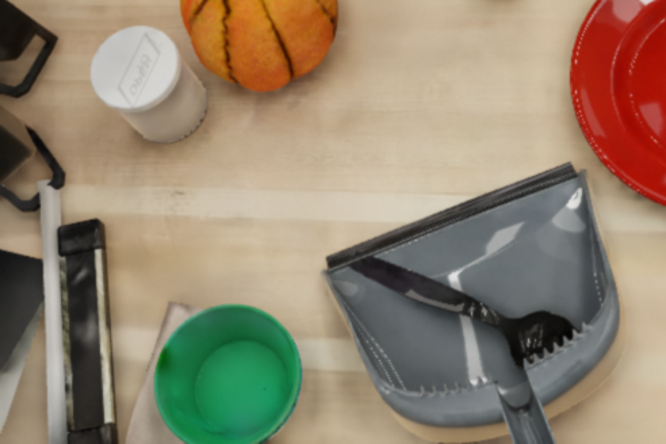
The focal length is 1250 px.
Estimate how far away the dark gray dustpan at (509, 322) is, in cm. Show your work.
Actual size ≈ 20.5 cm
Edge pixels: (369, 377), (617, 280)
Size in the image = sqrt((617 - 369)^2 + (377 - 280)^2) = 266 px
Depth = focal length * actual size / size in the image = 1250 * 20.5 / 266 = 96.3 cm
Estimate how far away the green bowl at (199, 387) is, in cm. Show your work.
Actual size ≈ 12.1 cm
Edge pixels: (154, 373), (301, 373)
Size in the image = 301 - 154 = 147 px
Depth = focal length * actual size / size in the image = 1250 * 12.1 / 147 = 102.9 cm
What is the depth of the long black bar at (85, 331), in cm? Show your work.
Actual size ≈ 4.2 cm
Edge pixels: (62, 333), (110, 330)
Size in the image = sqrt((110 - 62)^2 + (333 - 330)^2) = 48 px
Depth = focal length * actual size / size in the image = 1250 * 4.2 / 48 = 109.4 cm
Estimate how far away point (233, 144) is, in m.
1.13
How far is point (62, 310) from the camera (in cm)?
108.3
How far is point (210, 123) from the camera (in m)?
1.14
